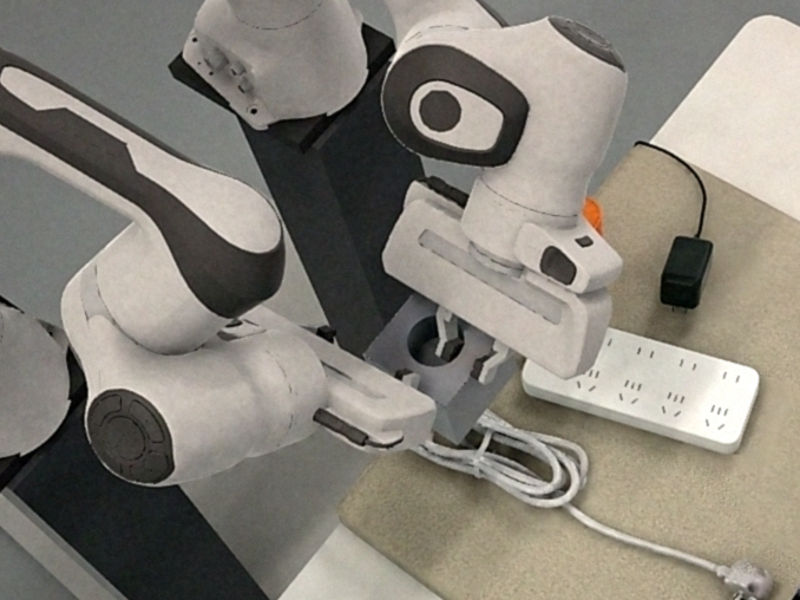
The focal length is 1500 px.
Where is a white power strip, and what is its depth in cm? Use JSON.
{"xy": [669, 382], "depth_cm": 142.5}
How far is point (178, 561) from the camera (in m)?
1.926
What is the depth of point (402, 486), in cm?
144.6
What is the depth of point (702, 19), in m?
2.628
